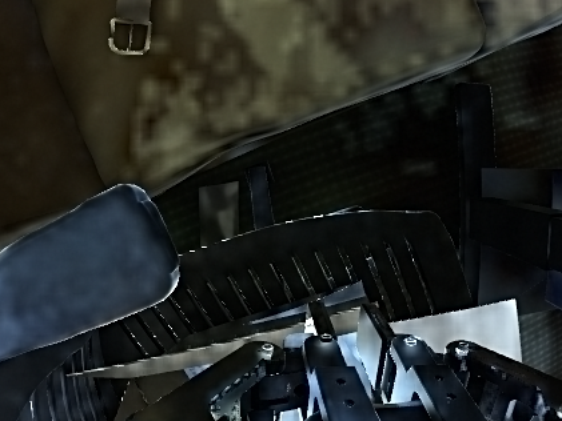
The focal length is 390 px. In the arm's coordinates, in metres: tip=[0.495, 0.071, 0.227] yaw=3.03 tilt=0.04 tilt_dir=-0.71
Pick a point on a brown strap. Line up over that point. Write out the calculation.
Brown strap: pixel (134, 5)
Where the gripper would land: (305, 231)
Gap right in the picture: about -0.202 m
Gap up in the picture: about 0.251 m
Picture right, in the arm's axes = (cos(yaw), sin(yaw)) = (cos(3.03), sin(3.03)) = (-0.994, 0.111)
Picture up, in the arm's axes = (-sin(yaw), cos(yaw)) = (-0.111, -0.994)
Move = gap right * picture right + gap up * picture up = -0.202 * (-0.994, 0.111) + 0.251 * (-0.111, -0.994) = (0.173, -0.272) m
New position = tip + move = (0.495, 0.071) + (0.173, -0.272) = (0.668, -0.201) m
Length of the move = sqrt(0.173^2 + (-0.272)^2) = 0.322 m
Lined up to begin with (within 0.02 m)? 0.322 >= 0.02, so no
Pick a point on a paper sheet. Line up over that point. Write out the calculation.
Paper sheet: pixel (339, 297)
Where the gripper would land: (305, 231)
Gap right in the picture: about 0.033 m
Gap up in the picture: about -0.054 m
Picture right, in the arm's axes = (cos(yaw), sin(yaw)) = (cos(3.03), sin(3.03)) = (-0.994, 0.111)
Picture up, in the arm's axes = (-sin(yaw), cos(yaw)) = (-0.111, -0.994)
Move = gap right * picture right + gap up * picture up = 0.033 * (-0.994, 0.111) + (-0.054) * (-0.111, -0.994) = (-0.027, 0.057) m
New position = tip + move = (0.495, 0.071) + (-0.027, 0.057) = (0.468, 0.128) m
Length of the move = sqrt((-0.027)^2 + 0.057^2) = 0.063 m
Lined up to begin with (within 0.02 m)? 0.063 >= 0.02, so no
